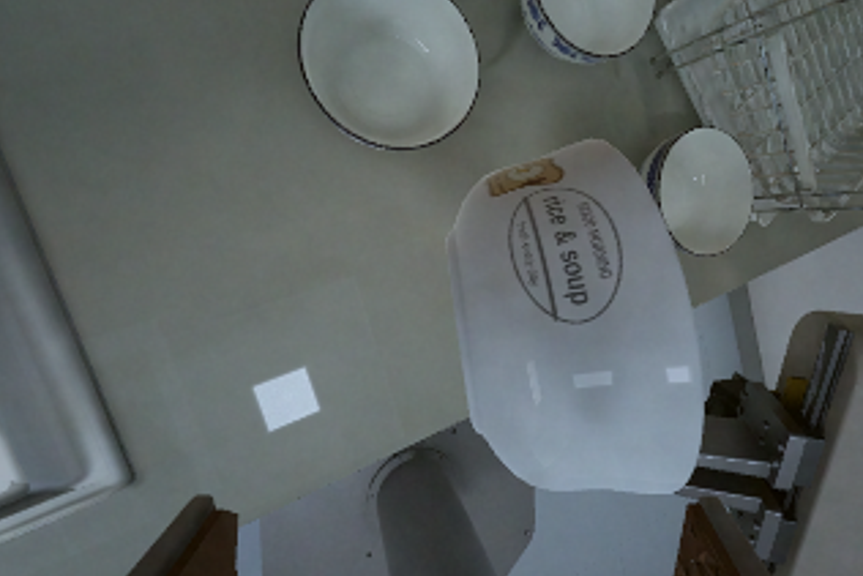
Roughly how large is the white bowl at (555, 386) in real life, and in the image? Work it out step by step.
Real size ≈ 11.3 cm
Edge pixels: (549, 153), (601, 488)
Apparent size = √((601 - 549)² + (488 - 153)²) = 339 px
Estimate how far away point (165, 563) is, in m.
0.07
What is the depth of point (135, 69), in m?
0.34
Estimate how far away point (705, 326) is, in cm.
168.1
